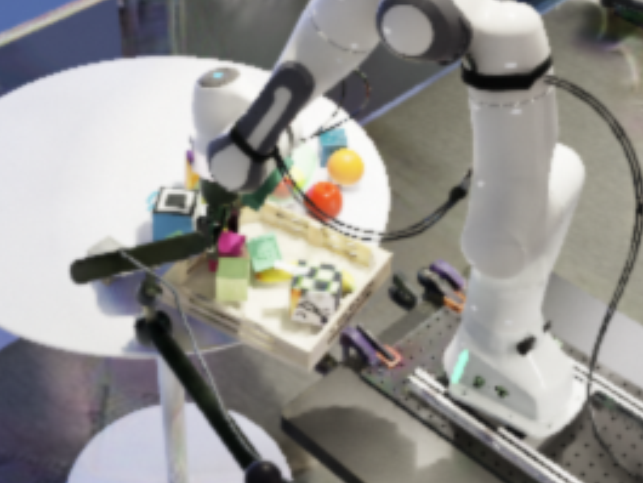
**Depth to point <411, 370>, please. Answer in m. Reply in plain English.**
Looks like 1.76 meters.

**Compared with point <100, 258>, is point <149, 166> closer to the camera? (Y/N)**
N

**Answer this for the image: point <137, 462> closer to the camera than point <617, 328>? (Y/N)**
N

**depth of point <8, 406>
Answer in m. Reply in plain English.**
The depth is 2.96 meters.

